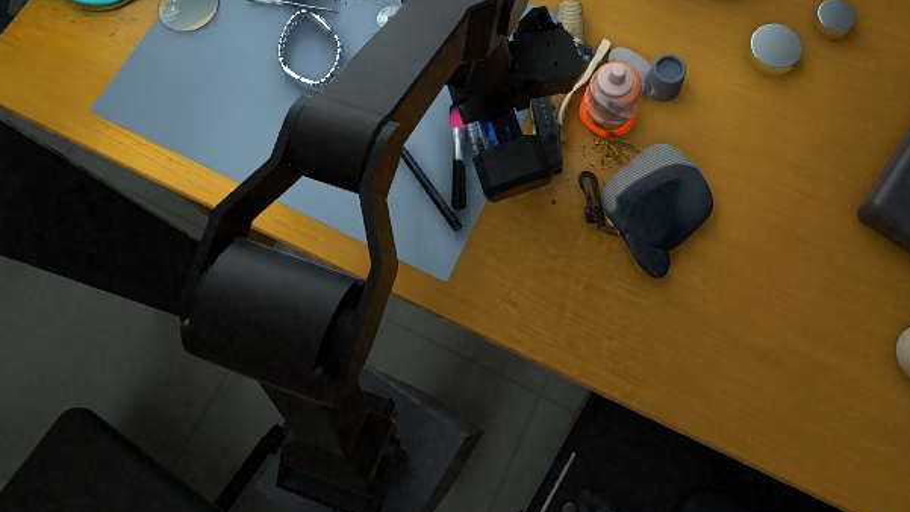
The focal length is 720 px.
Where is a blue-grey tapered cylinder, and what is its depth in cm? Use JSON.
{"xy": [674, 71], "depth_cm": 75.1}
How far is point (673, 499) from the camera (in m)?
0.742
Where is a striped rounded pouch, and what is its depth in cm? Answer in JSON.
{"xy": [677, 191], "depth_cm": 69.6}
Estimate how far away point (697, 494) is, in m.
0.729
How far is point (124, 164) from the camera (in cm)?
76.4
